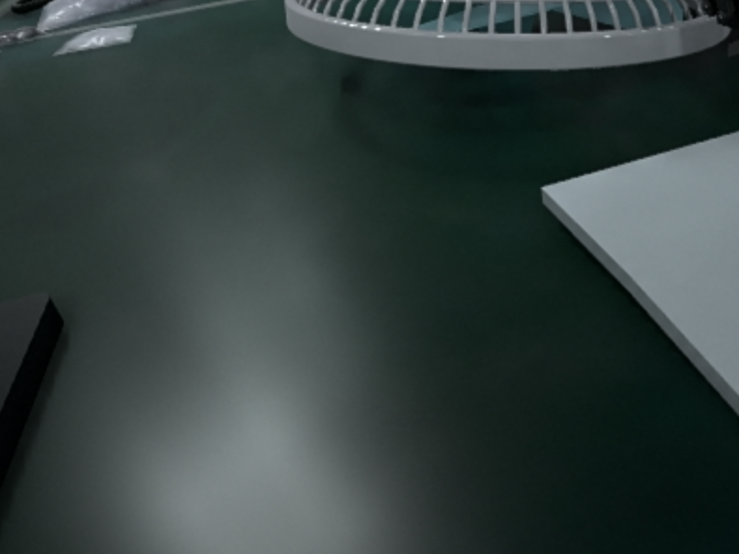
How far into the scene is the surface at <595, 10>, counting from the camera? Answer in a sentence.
From the lens, the surface at <595, 10> is about 362 mm away.
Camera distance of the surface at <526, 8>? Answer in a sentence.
From the lens, the surface at <526, 8> is about 310 mm away.
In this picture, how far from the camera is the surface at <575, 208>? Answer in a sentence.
The distance between the camera and the surface at <575, 208> comes out to 235 mm.
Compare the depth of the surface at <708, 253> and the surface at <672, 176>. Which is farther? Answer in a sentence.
Of the two, the surface at <708, 253> and the surface at <672, 176>, the farther is the surface at <672, 176>.
